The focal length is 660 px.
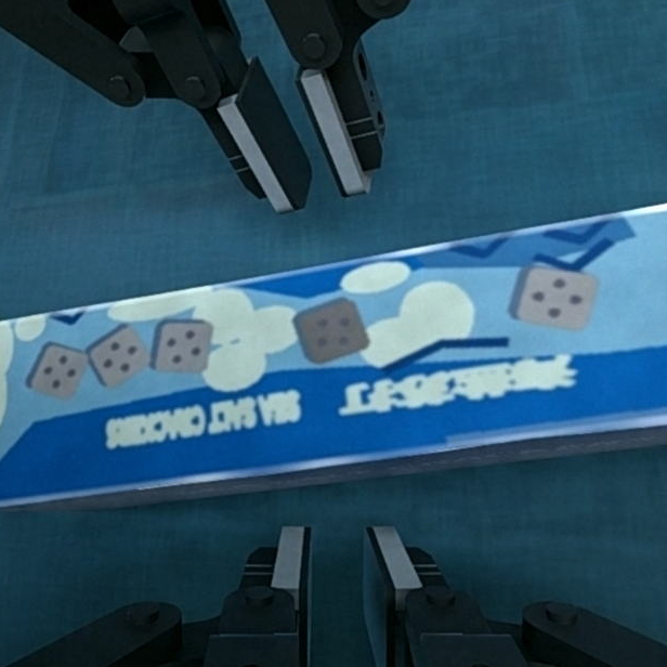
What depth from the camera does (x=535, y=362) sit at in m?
0.14

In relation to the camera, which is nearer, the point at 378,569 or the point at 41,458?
the point at 378,569

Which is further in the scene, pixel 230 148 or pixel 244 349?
pixel 230 148

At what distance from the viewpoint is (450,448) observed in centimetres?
14.0

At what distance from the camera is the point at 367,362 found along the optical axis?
0.15 metres

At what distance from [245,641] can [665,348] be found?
10.2 cm

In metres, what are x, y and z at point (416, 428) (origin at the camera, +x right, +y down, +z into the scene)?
(0.018, 0.020, 0.142)

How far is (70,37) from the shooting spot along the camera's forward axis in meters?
0.15

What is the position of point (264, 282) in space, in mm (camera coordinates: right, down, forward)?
(-17, -13, 161)

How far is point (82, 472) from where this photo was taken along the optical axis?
154 mm

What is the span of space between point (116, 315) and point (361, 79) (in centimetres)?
8.4

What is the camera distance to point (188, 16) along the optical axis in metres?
0.15

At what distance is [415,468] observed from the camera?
17.4cm

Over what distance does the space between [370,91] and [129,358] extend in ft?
0.30

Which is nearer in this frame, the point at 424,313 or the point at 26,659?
the point at 26,659

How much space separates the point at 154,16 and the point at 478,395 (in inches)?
4.26

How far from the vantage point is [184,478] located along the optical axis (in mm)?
149
